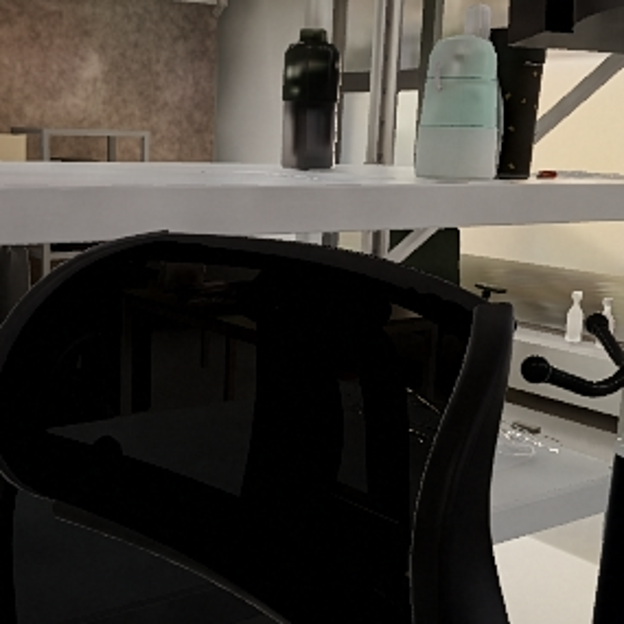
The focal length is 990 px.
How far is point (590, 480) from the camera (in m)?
1.44
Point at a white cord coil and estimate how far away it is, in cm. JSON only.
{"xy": [513, 445], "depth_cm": 150.7}
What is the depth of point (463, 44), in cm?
121.7
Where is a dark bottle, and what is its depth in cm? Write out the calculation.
Location: (316, 114)
Edges: (309, 168), (313, 28)
Size in the image = sqrt((313 - 309)^2 + (168 - 28)^2) = 140 px
Real size ≈ 20.4 cm
Depth = focal length * real size / size in the image = 990 * 20.4 / 140 = 144.3 cm
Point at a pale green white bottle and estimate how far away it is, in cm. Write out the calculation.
Location: (454, 95)
Edges: (455, 179), (471, 4)
Size in the image = sqrt((471 - 455)^2 + (179 - 4)^2) = 176 px
Real size ≈ 23.5 cm
Depth = focal length * real size / size in the image = 990 * 23.5 / 176 = 132.2 cm
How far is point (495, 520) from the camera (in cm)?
131.5
